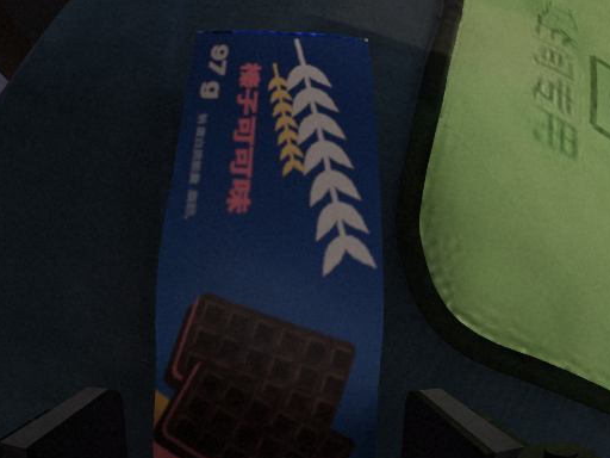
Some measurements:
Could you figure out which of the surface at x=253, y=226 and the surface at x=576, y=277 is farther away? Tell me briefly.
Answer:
The more distant is the surface at x=576, y=277.
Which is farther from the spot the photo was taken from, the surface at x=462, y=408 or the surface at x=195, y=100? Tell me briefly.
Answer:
The surface at x=195, y=100 is more distant.
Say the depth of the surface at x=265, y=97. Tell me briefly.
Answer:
About 4.4 in.
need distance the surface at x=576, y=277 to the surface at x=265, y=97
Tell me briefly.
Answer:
About 5.2 in, straight-line.
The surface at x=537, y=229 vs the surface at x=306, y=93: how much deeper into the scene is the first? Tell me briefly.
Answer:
That's about 1.3 in.
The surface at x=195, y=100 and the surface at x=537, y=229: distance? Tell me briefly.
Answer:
roughly 5.1 in
